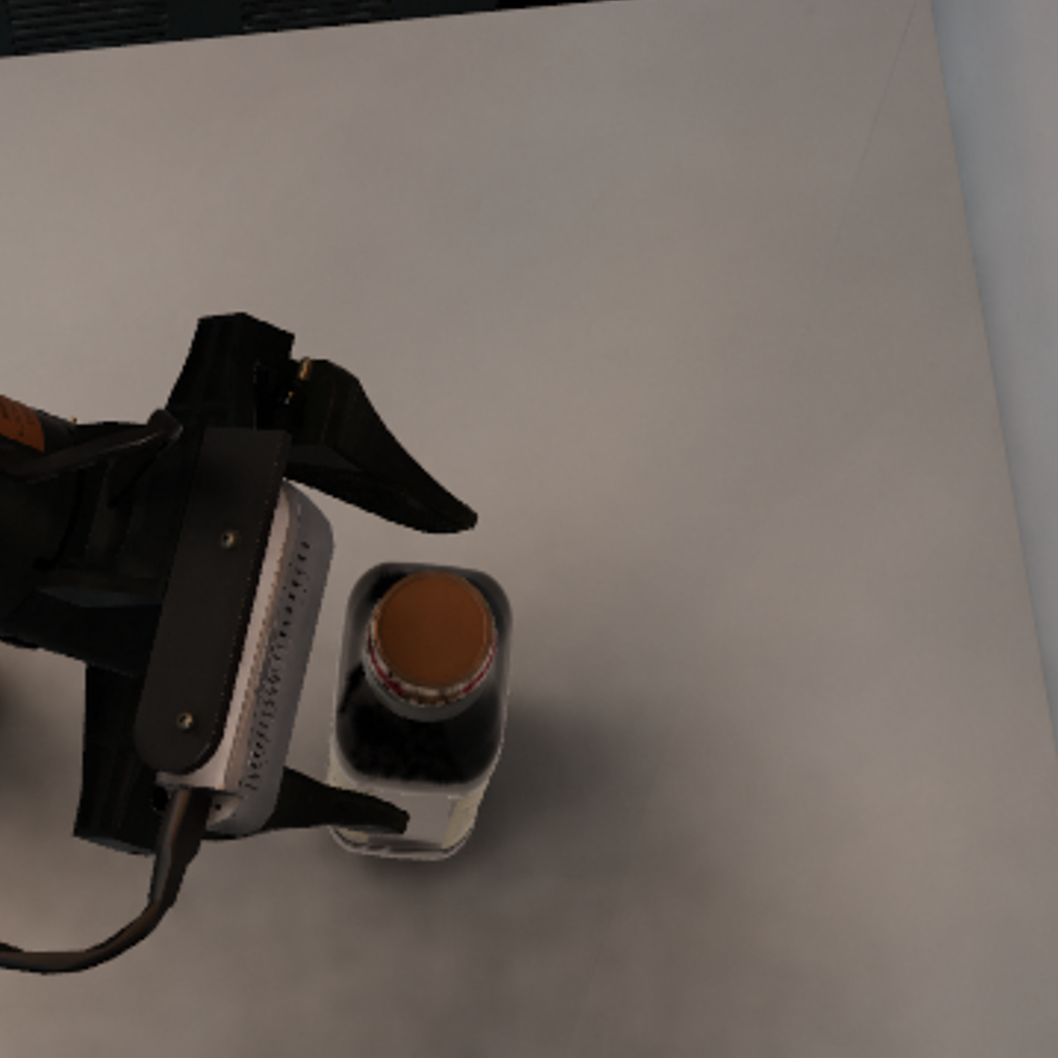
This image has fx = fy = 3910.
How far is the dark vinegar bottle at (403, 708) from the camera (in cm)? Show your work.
Physical span ~ 4.8 cm
Edge pixels: (333, 701), (503, 720)
Span in the image = sqrt((503 - 333)**2 + (720 - 701)**2) = 171 px
Depth = focal length * physical span / span in the image = 3910 * 4.8 / 171 = 109.8 cm
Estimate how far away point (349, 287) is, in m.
1.300
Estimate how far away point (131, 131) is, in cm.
130.4
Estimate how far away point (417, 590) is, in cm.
103.3
